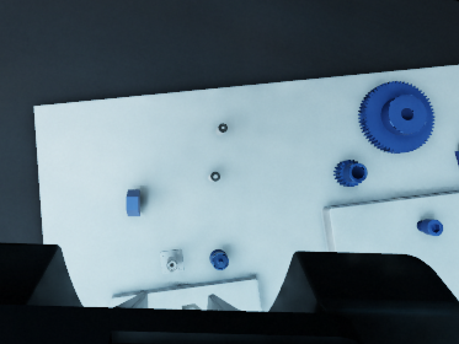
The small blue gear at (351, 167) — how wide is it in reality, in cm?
Best guess: 2.5 centimeters.
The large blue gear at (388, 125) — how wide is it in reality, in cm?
Best guess: 6.4 centimeters.
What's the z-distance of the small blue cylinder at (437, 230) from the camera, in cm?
About 27.8 centimeters from the camera.
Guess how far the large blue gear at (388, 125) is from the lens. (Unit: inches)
The large blue gear at (388, 125) sits about 11.7 inches away.
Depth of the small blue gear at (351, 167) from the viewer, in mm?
About 286 millimeters from the camera.
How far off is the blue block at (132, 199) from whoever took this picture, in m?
Roughly 0.270 meters from the viewpoint.
